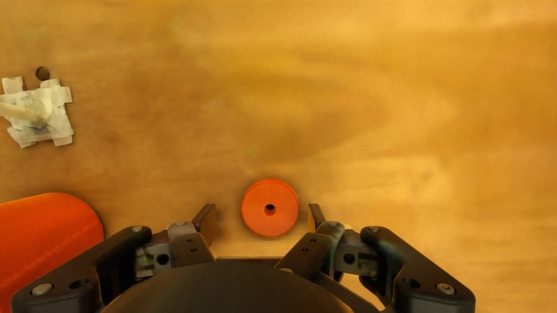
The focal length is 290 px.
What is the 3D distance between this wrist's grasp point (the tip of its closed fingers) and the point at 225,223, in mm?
27

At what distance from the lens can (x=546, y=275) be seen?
0.202m

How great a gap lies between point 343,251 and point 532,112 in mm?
154

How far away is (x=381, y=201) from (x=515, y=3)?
141 millimetres

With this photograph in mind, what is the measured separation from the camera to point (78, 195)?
19.7 centimetres

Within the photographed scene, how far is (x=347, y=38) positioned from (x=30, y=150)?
0.708ft

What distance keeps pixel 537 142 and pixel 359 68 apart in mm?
124

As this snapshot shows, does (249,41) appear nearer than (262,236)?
Yes

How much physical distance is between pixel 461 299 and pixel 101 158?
0.205 m

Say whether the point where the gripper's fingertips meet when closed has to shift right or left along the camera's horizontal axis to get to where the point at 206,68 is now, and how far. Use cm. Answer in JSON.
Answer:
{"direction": "left", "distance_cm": 3.4}

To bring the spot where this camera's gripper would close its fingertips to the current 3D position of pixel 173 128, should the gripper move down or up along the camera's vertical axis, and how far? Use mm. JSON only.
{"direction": "up", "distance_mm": 58}

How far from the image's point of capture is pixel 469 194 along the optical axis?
193mm

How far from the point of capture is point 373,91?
0.599 ft

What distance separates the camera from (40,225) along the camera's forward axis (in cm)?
15.3

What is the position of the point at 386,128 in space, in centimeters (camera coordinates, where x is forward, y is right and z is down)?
(18.6, 6.9, -1.8)

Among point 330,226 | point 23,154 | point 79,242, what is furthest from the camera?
point 23,154

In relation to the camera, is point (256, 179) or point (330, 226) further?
point (256, 179)

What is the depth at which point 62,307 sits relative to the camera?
87 mm

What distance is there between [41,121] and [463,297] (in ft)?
0.770

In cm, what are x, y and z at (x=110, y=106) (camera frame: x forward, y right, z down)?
(18.6, -10.7, -3.2)

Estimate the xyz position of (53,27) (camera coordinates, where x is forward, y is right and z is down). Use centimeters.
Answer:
(17.9, -13.7, -7.9)

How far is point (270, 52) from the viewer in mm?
179

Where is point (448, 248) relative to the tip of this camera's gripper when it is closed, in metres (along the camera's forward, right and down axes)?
(0.006, 0.127, 0.023)

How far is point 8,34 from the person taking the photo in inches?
7.09

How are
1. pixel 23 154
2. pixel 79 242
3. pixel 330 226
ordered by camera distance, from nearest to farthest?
1. pixel 330 226
2. pixel 79 242
3. pixel 23 154

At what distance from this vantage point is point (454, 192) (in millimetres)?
193
